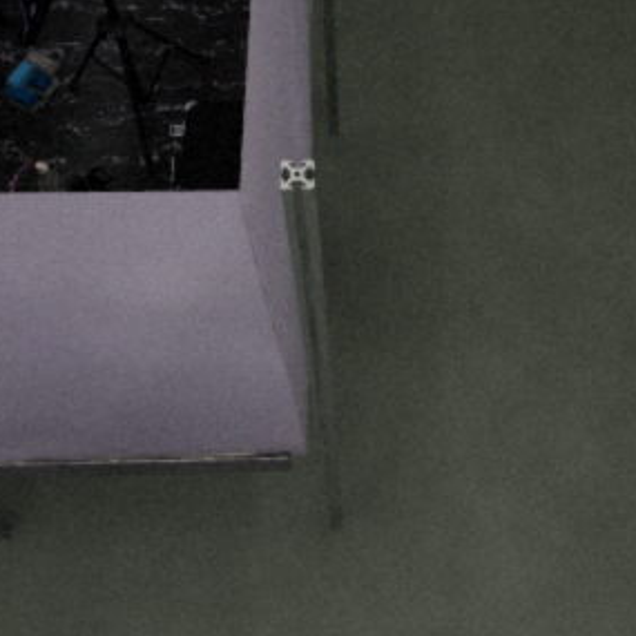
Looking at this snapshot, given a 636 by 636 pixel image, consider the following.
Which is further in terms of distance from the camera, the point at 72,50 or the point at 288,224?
the point at 72,50

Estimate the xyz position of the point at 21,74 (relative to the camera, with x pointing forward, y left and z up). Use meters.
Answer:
(1.943, 0.637, 0.522)

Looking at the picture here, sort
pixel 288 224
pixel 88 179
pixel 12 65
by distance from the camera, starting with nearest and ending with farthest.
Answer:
pixel 288 224
pixel 88 179
pixel 12 65

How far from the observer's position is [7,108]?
1986 millimetres

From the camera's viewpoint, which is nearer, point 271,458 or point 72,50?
point 271,458

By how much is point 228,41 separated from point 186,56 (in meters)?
0.103

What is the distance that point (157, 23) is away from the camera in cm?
206.6

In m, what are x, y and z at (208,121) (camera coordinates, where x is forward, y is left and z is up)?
(1.879, 0.231, 0.411)

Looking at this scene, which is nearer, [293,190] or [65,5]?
[293,190]

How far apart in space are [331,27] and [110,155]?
76.8cm

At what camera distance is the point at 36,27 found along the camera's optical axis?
4.893 ft

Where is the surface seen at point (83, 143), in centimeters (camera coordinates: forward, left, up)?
(194.4, 50.2, 37.4)

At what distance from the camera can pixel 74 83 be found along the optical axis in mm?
1961

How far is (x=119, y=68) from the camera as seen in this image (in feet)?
6.626

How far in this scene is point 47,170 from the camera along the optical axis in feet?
5.227

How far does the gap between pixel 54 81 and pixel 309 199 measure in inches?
53.34

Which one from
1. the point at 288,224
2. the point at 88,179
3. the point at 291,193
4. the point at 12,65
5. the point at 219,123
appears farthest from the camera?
the point at 12,65

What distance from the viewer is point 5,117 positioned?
77.85 inches

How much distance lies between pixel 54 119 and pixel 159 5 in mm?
376

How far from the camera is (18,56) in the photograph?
2040 millimetres

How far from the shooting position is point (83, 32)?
2.062 meters

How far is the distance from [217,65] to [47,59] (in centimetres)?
36.1

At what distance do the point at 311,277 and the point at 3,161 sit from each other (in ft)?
3.841
